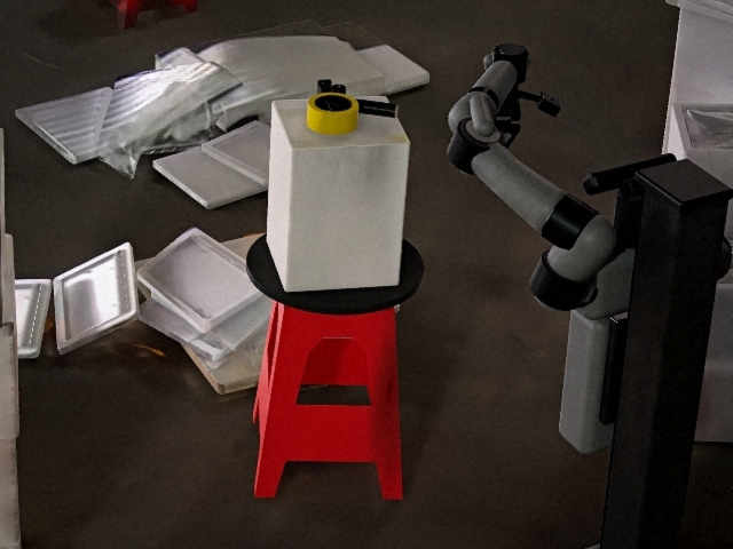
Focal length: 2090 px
> What is the distance between the camera and the spot at (375,397), in feet? Tell me briefly.
Somewhere near 14.9 feet.
> What is the distance between the camera and the lid @ (209,293), in feet? Tell me briefly.
Somewhere near 16.9 feet.
> What is the distance between the camera and the white styrofoam box @ (328,209), in feet? Tell me briefly.
Somewhere near 14.1 feet.
> What is the distance between the camera and the black round turntable @ (410,269), in feet? Tell me briefly.
Somewhere near 14.8 feet.
> What is the distance between the camera and the spot at (698,141), in feet? Tell me briefly.
Somewhere near 16.0 feet.
> What is the distance between the camera and the red plastic stool @ (313,350), in feet? Tell me briefly.
Somewhere near 15.8 feet.
> The spot at (389,403) is how far from the camera, in feet? Tell me briefly.
Depth: 14.9 feet.
